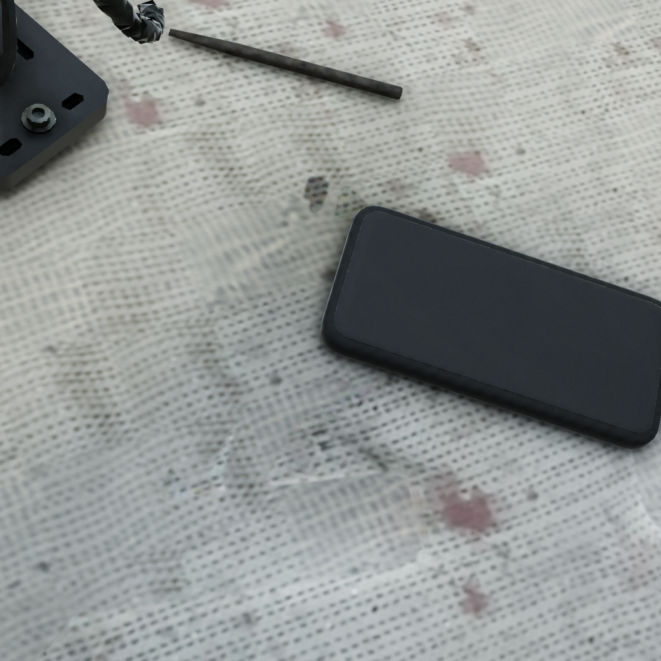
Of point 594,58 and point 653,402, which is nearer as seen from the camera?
point 653,402

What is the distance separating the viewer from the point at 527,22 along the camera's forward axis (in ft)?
2.06

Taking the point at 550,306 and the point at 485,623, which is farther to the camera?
the point at 550,306

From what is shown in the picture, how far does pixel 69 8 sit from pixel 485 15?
20.3 centimetres

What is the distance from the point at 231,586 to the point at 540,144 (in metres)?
0.26

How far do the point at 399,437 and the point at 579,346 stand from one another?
90 mm

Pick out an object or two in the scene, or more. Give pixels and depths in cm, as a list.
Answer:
- black phone [472,324]: 53.3 cm
- thin dark scriber [230,47]: 57.8 cm

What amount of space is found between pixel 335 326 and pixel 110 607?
144 millimetres

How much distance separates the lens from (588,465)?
0.53 metres

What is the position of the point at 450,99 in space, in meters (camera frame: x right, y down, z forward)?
(0.057, -0.110, 0.598)

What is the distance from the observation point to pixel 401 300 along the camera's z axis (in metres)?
0.53

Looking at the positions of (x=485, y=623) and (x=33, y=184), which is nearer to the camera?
(x=485, y=623)

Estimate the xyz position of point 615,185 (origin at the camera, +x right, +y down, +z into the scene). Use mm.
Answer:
(135, -69, 595)

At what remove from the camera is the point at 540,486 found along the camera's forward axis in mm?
518

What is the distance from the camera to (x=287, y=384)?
0.52 metres

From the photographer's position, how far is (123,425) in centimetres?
49.4

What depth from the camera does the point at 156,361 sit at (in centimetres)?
50.9

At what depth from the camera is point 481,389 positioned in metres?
0.52
